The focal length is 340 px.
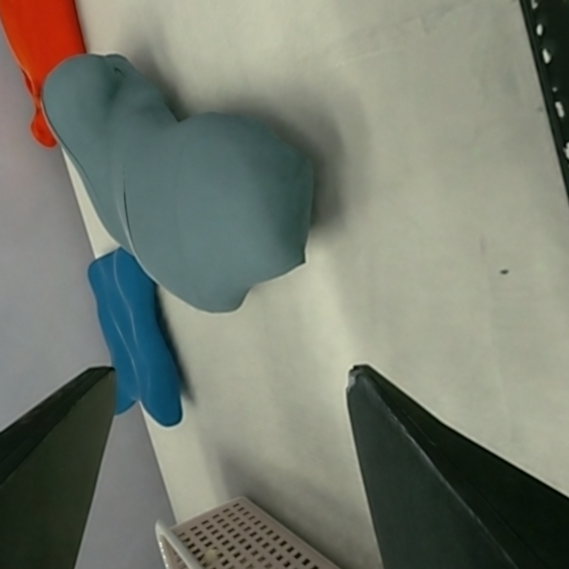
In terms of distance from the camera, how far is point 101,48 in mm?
363

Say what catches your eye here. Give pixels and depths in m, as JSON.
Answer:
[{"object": "basket", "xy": [177, 532], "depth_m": 0.395}, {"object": "blue cloth", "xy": [126, 327], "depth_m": 0.498}]

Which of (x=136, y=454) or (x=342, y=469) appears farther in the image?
(x=136, y=454)

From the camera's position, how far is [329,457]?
1.030 feet

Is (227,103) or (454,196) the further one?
(227,103)

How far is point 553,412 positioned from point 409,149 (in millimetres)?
141

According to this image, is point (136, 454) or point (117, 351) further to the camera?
point (136, 454)

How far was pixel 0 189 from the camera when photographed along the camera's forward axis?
21.41 inches

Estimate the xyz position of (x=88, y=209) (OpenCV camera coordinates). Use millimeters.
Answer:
(-377, -146, 583)

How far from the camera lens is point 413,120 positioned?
17.3 centimetres

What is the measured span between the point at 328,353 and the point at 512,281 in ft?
0.44

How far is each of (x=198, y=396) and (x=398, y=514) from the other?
443 mm

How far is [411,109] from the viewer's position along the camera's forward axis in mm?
171

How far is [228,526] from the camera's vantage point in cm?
40.3

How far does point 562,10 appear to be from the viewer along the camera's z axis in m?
0.13

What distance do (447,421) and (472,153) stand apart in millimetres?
152

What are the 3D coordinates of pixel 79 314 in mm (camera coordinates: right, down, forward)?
(-420, 58, 641)

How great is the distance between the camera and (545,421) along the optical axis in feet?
0.62
